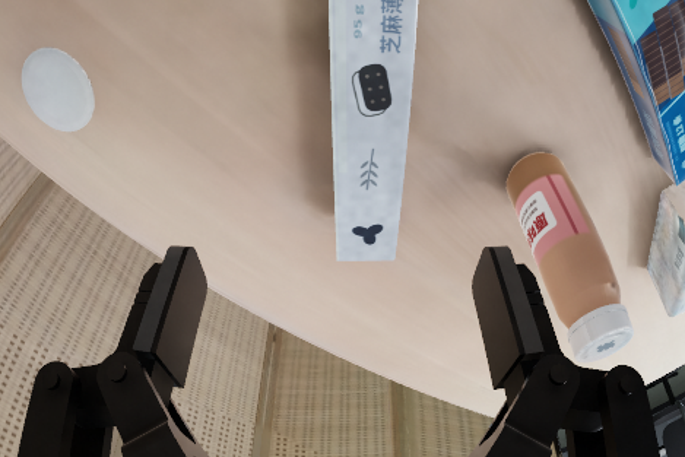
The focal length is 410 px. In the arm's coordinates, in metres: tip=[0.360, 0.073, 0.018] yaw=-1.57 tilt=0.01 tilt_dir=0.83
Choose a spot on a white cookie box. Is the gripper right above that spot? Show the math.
White cookie box: pixel (370, 32)
Spot straight below the gripper: (342, 86)
Gap right in the image ≈ 0.014 m
Gap up in the image ≈ 0.030 m
Image right, in the arm's axes = (cos(yaw), sin(yaw)) = (cos(-1.57), sin(-1.57)) = (0.001, -1.000)
Image up, in the arm's axes = (-sin(yaw), cos(yaw)) = (1.000, 0.001)
Move = gap right * image right + gap up * image up = 0.014 * (0.001, -1.000) + 0.030 * (1.000, 0.001) = (0.030, -0.014) m
Target = tip + move = (0.360, 0.073) + (0.030, -0.014) = (0.390, 0.059) m
Distance to move = sqrt(0.030^2 + (-0.014)^2) = 0.033 m
Lined up (within 0.02 m)? 0.033 >= 0.02, so no
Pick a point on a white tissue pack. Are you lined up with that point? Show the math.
White tissue pack: pixel (679, 260)
Spot straight below the gripper: (342, 86)
Gap right in the image ≈ 0.330 m
Gap up in the image ≈ -0.159 m
Image right, in the arm's axes = (cos(yaw), sin(yaw)) = (cos(-1.57), sin(-1.57)) = (0.001, -1.000)
Image up, in the arm's axes = (-sin(yaw), cos(yaw)) = (1.000, 0.001)
Move = gap right * image right + gap up * image up = 0.330 * (0.001, -1.000) + (-0.159) * (1.000, 0.001) = (-0.159, -0.330) m
Target = tip + move = (0.360, 0.073) + (-0.159, -0.330) = (0.201, -0.257) m
Distance to move = sqrt((-0.159)^2 + (-0.330)^2) = 0.366 m
Lined up (within 0.02 m)? 0.366 >= 0.02, so no
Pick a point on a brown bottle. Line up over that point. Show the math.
Brown bottle: pixel (557, 221)
Spot straight below the gripper: (342, 86)
Gap right in the image ≈ 0.140 m
Gap up in the image ≈ -0.079 m
Image right, in the arm's axes = (cos(yaw), sin(yaw)) = (cos(-1.57), sin(-1.57)) = (0.001, -1.000)
Image up, in the arm's axes = (-sin(yaw), cos(yaw)) = (1.000, 0.001)
Move = gap right * image right + gap up * image up = 0.140 * (0.001, -1.000) + (-0.079) * (1.000, 0.001) = (-0.079, -0.140) m
Target = tip + move = (0.360, 0.073) + (-0.079, -0.140) = (0.281, -0.067) m
Distance to move = sqrt((-0.079)^2 + (-0.140)^2) = 0.161 m
Lined up before the move (within 0.02 m)? 0.161 >= 0.02, so no
